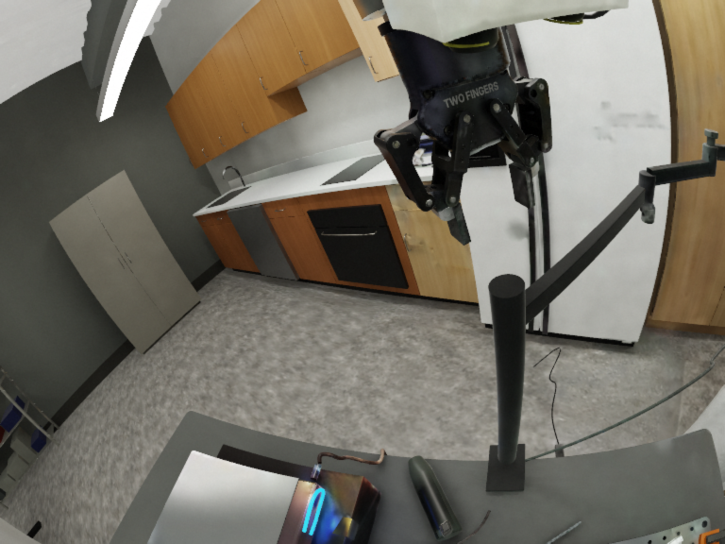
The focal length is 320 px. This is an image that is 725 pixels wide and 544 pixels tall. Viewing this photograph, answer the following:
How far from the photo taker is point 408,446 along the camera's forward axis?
1266 millimetres

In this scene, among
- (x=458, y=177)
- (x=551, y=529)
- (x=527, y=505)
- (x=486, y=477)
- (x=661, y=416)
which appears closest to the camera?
(x=458, y=177)

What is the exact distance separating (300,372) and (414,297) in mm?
913

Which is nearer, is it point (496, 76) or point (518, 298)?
point (496, 76)

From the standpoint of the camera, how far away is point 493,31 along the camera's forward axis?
9.0 centimetres

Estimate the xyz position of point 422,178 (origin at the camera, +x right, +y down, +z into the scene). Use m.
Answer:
(0.282, -0.443, 1.424)

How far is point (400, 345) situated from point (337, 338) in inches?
18.46

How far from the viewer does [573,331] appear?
1.266 meters

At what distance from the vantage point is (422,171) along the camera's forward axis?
1481 millimetres

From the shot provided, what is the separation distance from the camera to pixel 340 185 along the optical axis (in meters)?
1.769

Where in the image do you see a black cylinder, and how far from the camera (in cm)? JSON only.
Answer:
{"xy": [429, 487], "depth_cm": 38.8}

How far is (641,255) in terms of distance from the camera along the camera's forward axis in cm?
86.8

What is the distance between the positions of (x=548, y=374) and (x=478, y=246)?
711 mm

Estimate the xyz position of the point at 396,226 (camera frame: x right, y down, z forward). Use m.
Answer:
(0.190, -0.253, 1.724)

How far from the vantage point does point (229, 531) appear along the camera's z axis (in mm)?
312

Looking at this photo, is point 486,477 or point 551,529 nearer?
point 551,529

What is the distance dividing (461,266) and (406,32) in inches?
62.39

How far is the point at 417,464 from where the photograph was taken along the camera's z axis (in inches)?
16.95
